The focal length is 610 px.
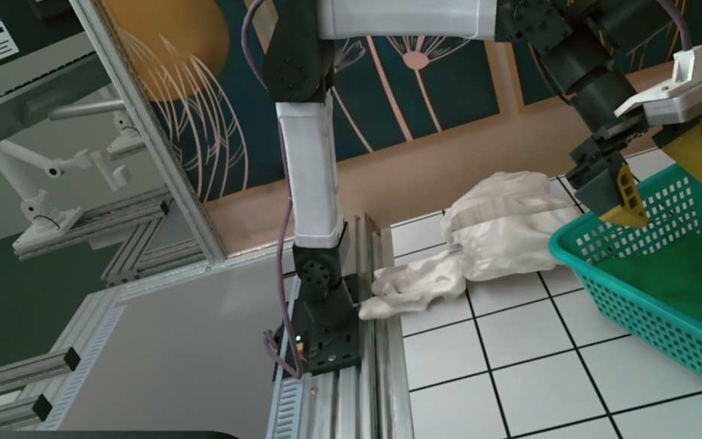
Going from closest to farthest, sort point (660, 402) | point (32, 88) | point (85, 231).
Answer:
point (660, 402) < point (32, 88) < point (85, 231)

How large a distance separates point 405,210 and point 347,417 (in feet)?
1.70

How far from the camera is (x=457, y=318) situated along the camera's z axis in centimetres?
79.8

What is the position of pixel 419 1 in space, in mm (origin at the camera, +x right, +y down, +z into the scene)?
(68, -216, 602)

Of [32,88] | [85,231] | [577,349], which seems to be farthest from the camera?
[85,231]

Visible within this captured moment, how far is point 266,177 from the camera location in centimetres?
112.3

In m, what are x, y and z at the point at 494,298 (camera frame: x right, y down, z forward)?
(0.191, 0.105, 0.807)

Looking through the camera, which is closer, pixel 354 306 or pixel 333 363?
pixel 333 363

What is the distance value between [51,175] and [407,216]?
896mm

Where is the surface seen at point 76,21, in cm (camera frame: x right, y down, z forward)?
(-49.4, -35.7, 110.5)

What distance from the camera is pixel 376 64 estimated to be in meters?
1.02

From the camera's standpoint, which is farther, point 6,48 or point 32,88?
point 32,88

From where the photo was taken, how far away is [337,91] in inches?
41.16

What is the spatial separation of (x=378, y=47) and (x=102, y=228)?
34.86 inches

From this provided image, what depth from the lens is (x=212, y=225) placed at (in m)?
1.16

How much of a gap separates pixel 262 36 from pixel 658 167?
2.191 ft

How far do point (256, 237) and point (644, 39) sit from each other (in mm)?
787

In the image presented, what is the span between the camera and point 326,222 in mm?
756

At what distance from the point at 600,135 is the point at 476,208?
0.25m

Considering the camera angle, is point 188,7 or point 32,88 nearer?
point 188,7

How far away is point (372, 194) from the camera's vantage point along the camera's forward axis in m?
1.14

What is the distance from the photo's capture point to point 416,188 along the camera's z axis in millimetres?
1131

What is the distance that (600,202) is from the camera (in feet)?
1.89
